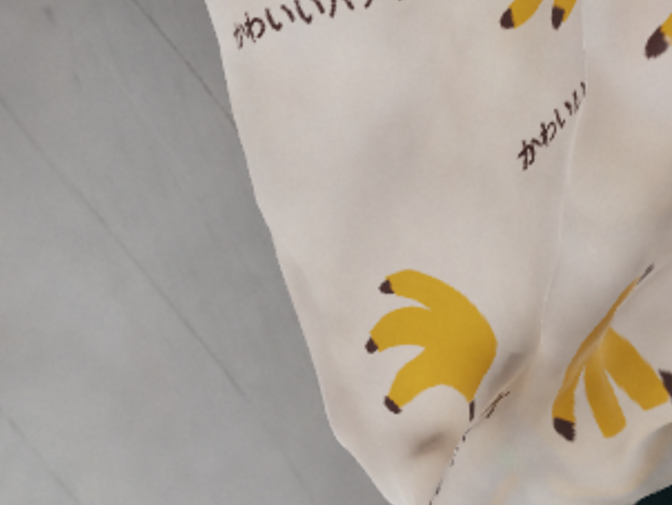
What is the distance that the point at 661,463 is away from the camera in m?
0.282

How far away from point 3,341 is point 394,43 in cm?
29.9

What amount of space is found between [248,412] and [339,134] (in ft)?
0.822

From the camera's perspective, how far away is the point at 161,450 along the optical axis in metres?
0.602

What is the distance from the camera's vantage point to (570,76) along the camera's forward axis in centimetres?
32.6

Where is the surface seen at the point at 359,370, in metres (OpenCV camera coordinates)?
(0.009, 0.043, 0.426)

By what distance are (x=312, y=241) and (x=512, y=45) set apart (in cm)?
11.5

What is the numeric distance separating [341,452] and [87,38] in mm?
263

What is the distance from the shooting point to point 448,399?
1.282 ft

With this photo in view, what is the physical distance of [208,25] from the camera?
68.8 cm

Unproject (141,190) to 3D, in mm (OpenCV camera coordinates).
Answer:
(-103, -33, 646)

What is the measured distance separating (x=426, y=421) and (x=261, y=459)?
0.227m

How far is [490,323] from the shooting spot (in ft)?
1.214

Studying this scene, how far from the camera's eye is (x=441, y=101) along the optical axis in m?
0.375

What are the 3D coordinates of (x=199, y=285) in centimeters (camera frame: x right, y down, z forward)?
(-7.2, 1.8, 63.7)

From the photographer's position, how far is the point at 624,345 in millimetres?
260

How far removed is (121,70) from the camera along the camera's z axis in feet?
2.182

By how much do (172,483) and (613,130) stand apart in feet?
1.248
